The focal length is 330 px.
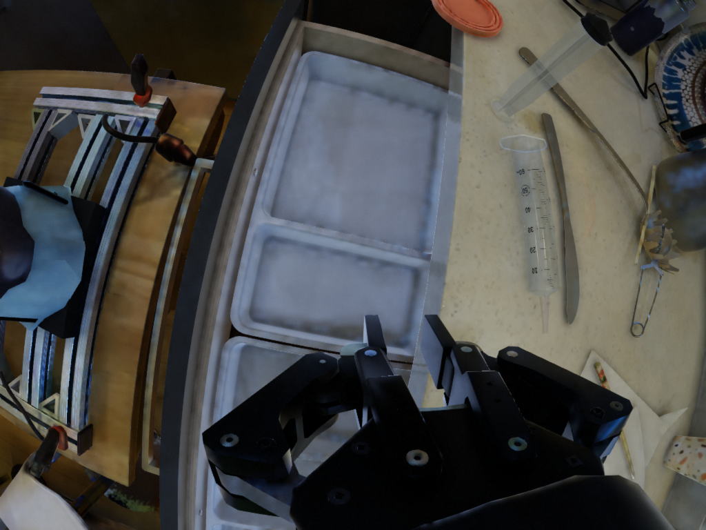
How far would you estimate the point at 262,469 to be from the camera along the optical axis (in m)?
0.068

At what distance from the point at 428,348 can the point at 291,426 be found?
8.0 centimetres

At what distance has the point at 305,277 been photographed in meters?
0.389

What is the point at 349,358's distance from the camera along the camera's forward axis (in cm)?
12.6

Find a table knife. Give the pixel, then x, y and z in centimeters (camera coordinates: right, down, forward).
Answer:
(570,274), at (21.4, 0.9, 27.5)

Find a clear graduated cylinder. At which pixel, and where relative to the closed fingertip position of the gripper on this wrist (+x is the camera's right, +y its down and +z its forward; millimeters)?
(542, 277), offset (134, -25, 76)

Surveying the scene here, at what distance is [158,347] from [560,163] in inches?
17.50

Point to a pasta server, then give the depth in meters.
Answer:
(573,107), 0.301 meters

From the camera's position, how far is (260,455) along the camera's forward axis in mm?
68

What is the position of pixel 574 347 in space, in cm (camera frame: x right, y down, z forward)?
(22.4, 8.3, 27.4)

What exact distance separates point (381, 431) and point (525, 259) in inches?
9.83

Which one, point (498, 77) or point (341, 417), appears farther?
point (341, 417)

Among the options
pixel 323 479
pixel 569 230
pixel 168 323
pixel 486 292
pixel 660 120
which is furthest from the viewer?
pixel 168 323

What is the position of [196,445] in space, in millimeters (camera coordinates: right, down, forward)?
(-151, 175, 261)

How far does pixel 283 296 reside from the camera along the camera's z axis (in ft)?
1.251

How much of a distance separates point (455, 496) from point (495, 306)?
0.224m

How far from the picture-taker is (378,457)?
0.072 m

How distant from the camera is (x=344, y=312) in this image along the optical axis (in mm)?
394

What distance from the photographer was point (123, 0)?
0.508m

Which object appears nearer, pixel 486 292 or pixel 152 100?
pixel 486 292
